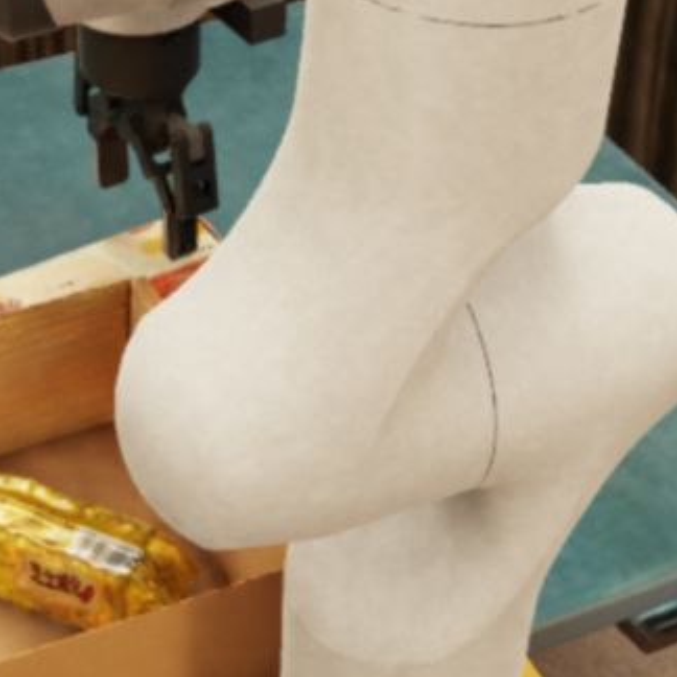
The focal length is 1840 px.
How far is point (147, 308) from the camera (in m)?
1.130
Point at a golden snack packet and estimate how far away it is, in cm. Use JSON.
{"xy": [101, 588], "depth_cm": 102.8}
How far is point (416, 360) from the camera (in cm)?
65.3
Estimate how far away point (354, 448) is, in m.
0.668
